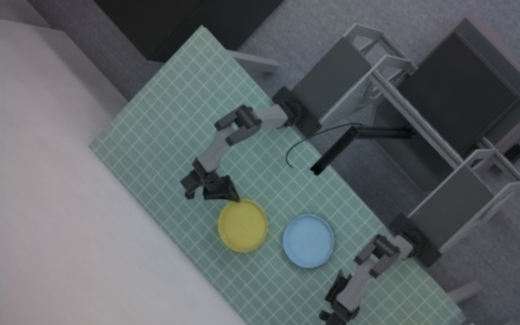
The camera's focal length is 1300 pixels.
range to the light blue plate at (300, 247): 14.7 ft
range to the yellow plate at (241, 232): 14.7 ft
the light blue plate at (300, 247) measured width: 0.6 ft
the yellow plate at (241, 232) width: 0.6 ft
